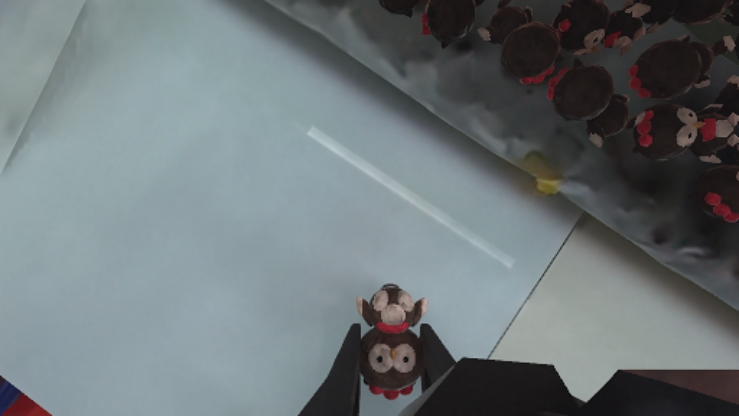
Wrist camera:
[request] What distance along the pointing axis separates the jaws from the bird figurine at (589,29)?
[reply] About 7.1 centimetres
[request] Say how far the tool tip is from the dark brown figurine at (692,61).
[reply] About 15.9 centimetres
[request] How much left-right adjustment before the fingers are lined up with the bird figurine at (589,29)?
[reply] Right by 8.3 centimetres
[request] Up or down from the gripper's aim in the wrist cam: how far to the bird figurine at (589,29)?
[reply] Up by 10.0 centimetres
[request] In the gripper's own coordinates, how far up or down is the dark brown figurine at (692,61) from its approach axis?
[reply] Up by 9.0 centimetres
